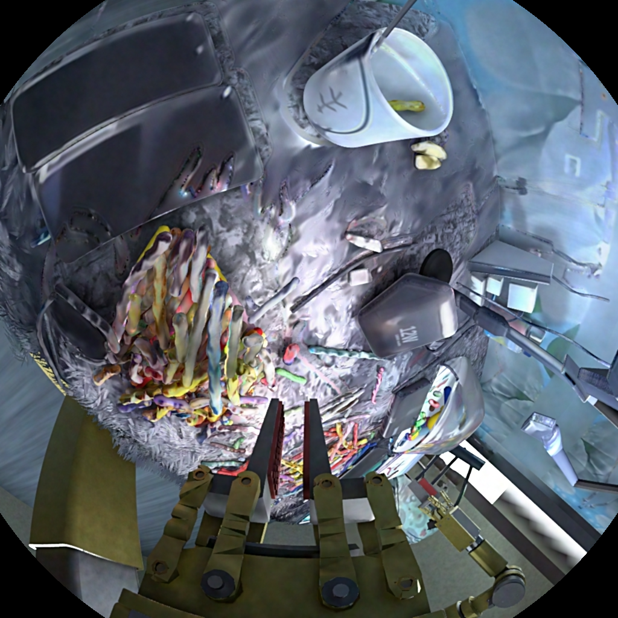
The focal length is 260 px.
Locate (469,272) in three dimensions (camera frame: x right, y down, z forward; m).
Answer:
(0.247, -0.056, 0.336)

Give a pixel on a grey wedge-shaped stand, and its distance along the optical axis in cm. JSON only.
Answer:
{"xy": [501, 264], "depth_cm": 28.6}

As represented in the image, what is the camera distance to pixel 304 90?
0.474ft

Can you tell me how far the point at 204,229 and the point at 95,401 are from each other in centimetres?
20.4

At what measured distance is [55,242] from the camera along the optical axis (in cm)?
10.9

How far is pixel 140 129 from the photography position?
0.109 metres

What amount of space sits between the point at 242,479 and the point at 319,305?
176 mm

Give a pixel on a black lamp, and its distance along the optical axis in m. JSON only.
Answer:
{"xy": [588, 385], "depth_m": 0.073}

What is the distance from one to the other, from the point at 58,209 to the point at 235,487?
196 millimetres

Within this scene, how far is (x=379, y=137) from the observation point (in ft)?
0.456

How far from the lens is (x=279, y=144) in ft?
0.538

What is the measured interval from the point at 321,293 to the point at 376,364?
5.47 inches

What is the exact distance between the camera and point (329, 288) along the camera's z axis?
231 millimetres

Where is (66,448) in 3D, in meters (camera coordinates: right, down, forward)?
(-0.385, 0.221, 0.227)

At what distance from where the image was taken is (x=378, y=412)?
0.372 meters

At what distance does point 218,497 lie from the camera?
0.079 meters

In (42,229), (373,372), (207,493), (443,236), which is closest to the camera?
(207,493)

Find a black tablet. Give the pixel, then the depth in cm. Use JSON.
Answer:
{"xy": [124, 88], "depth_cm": 8.9}

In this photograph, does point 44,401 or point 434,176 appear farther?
point 44,401

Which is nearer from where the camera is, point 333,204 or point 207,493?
point 207,493
